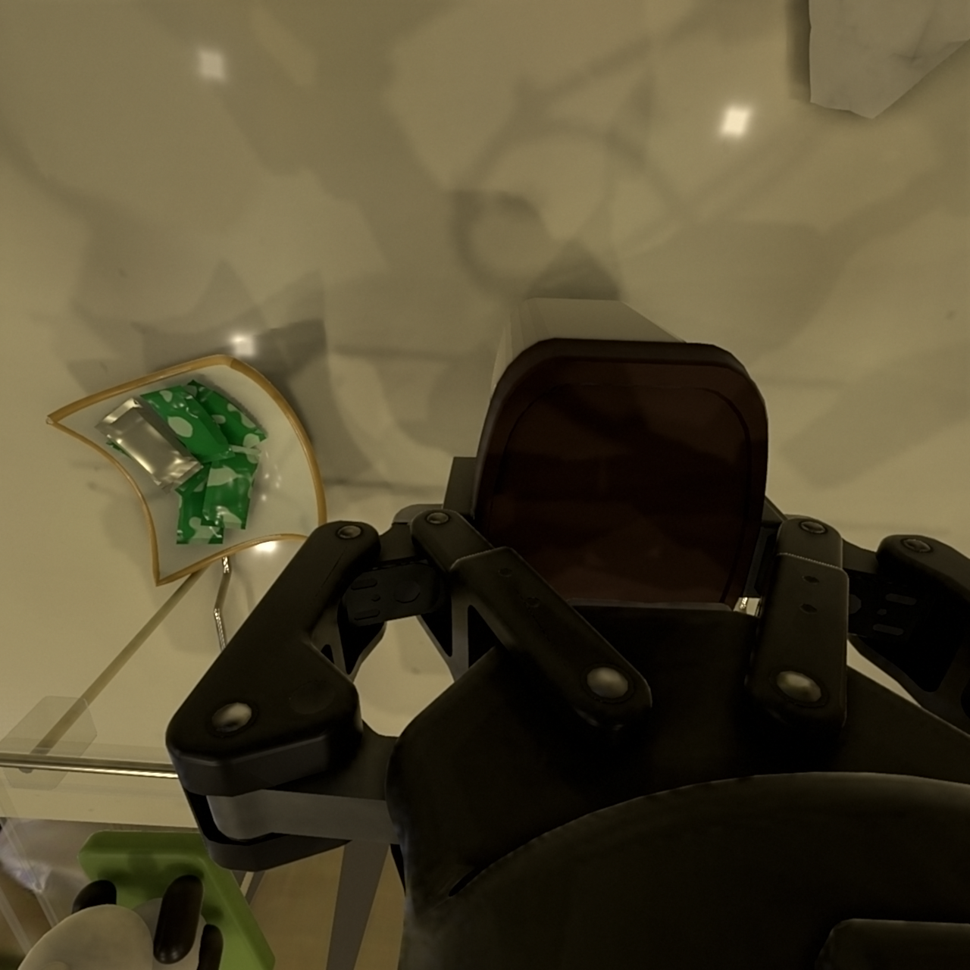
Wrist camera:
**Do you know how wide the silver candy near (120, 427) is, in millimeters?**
Maybe 19 millimeters.

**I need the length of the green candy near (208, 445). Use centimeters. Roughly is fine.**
Probably 4 centimeters.

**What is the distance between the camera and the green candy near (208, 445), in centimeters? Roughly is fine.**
23 centimeters or so.

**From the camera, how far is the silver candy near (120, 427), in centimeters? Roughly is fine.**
22 centimeters or so.

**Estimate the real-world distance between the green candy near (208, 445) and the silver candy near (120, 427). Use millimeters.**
Looks like 33 millimeters.

